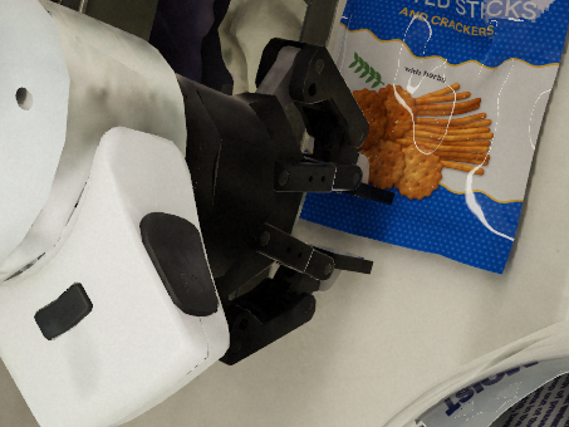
Please report the distance between the lens and point x=354, y=217. Measure in cm. Answer: 46.4
Does point x=215, y=243 sit beyond the 10 centimeters mark from the camera? Answer: yep
How far apart are point x=231, y=212 and point x=243, y=394 in real space, point to point (cm)? Answer: 22.1
How far away does point x=475, y=160 sit from the point where this was shot (cm)? Answer: 42.6
What's the z-distance of point x=201, y=123 from the camera (cm)? Answer: 28.2
Give an estimate of the distance between point x=475, y=160 and point x=215, y=243. Measure in cm. Answer: 17.6
From where this photo was taken, how far away is point x=243, y=394 (cm)? Answer: 49.0
